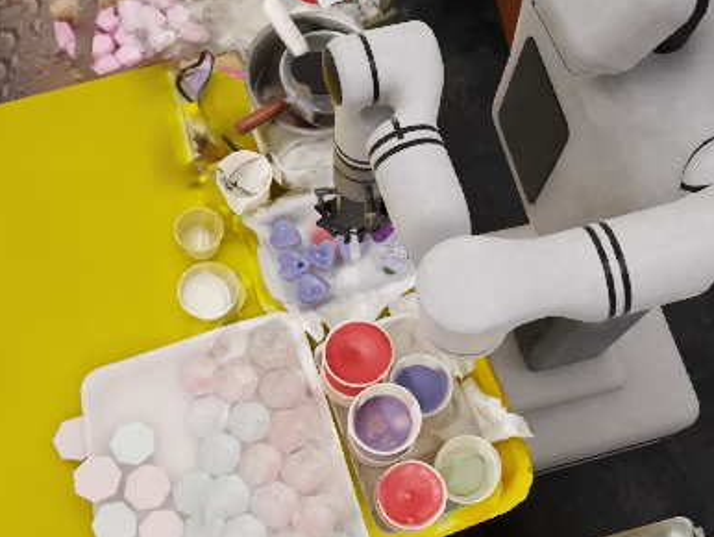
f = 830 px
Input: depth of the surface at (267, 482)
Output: about 0.900 m
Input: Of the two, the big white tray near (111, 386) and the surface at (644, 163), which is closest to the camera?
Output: the surface at (644, 163)
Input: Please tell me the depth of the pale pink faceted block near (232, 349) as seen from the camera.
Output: about 0.948 m
